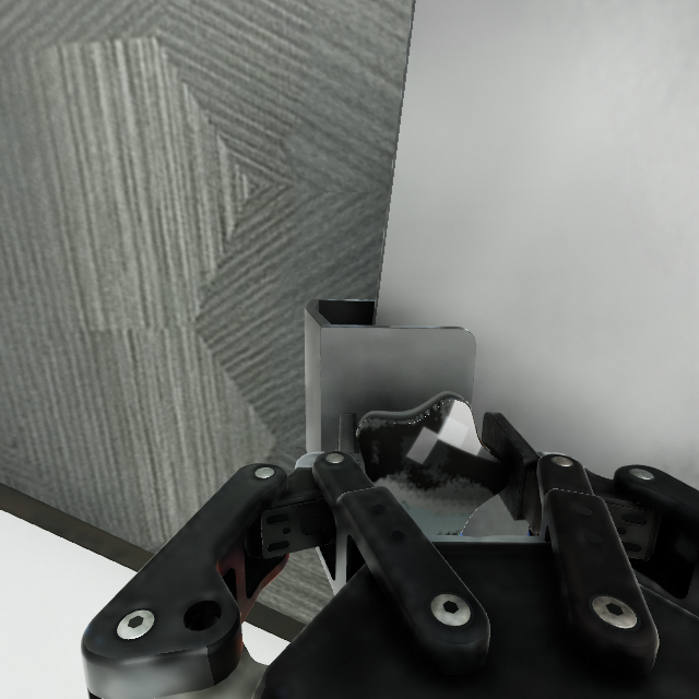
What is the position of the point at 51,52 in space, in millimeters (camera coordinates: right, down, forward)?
(-639, -636, 936)

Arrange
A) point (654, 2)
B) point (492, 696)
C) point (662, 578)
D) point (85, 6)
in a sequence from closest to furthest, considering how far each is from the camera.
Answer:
point (492, 696)
point (662, 578)
point (654, 2)
point (85, 6)

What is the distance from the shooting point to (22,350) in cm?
111.7

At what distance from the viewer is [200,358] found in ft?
3.624

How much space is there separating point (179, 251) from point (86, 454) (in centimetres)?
62.5

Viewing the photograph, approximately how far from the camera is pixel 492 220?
20.7cm

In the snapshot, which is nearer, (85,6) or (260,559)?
(260,559)

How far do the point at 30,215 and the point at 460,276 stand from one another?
118.0 cm

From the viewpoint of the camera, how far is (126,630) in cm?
6.7

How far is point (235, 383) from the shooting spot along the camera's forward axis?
1.119 m

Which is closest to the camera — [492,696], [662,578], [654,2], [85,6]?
[492,696]

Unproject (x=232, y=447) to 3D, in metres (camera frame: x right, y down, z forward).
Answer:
(-0.314, 0.261, 1.166)

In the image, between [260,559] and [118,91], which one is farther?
[118,91]

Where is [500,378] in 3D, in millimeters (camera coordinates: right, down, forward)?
(78, 15, 225)

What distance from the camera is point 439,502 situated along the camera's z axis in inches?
5.40

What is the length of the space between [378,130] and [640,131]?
849 mm

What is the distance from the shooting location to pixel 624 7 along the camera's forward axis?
7.26 inches

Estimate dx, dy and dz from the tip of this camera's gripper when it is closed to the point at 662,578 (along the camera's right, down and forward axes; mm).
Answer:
(52, 25, -59)

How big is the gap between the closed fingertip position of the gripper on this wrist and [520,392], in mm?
85

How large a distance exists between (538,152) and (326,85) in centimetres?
88.3

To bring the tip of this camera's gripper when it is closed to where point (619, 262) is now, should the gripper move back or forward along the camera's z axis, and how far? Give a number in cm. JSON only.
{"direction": "forward", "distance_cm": 4.0}

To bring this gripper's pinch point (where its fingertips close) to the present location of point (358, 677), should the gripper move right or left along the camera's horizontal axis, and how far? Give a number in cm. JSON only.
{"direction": "left", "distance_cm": 2.5}

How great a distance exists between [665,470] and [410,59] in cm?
24.2

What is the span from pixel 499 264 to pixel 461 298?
0.94 inches

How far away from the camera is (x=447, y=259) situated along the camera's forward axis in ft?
0.697

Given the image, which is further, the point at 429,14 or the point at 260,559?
the point at 429,14

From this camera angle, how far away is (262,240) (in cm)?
102.2
